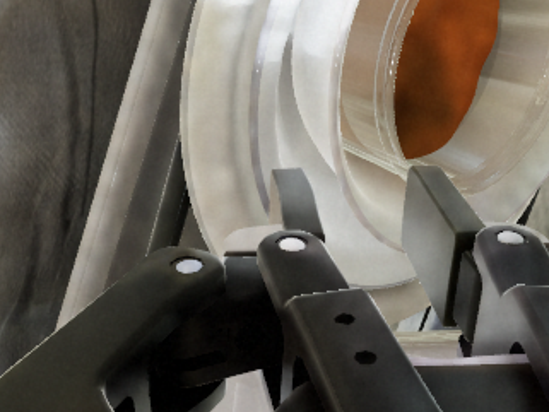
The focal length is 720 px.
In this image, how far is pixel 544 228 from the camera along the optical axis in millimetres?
453

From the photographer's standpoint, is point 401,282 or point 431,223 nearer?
point 431,223

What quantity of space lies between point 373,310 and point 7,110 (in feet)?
0.784

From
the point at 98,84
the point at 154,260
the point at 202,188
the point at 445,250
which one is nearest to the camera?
the point at 154,260

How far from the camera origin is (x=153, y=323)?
10.4cm

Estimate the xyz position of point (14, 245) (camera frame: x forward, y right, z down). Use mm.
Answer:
(314, -114, 17)

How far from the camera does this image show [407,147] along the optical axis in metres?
0.298

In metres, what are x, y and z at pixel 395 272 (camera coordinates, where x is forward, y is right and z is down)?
(0.318, 0.053, 0.029)

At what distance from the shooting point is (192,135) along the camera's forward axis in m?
0.234

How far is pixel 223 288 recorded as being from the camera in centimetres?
12.0

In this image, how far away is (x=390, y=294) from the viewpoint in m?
0.329

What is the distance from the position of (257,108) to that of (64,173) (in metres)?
0.117

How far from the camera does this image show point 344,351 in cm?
9.1

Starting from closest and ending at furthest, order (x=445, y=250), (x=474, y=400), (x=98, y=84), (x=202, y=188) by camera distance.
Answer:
(x=474, y=400) → (x=445, y=250) → (x=202, y=188) → (x=98, y=84)

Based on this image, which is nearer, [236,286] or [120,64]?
[236,286]

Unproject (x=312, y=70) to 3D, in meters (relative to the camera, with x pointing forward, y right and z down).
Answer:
(0.243, 0.013, -0.045)

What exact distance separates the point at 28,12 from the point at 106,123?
0.188 feet

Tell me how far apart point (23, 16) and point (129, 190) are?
0.081 meters

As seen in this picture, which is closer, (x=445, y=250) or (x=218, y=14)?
(x=445, y=250)

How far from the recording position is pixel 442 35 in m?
0.287

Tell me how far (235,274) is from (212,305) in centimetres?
1.0

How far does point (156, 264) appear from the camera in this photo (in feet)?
0.392

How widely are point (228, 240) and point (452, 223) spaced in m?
0.044
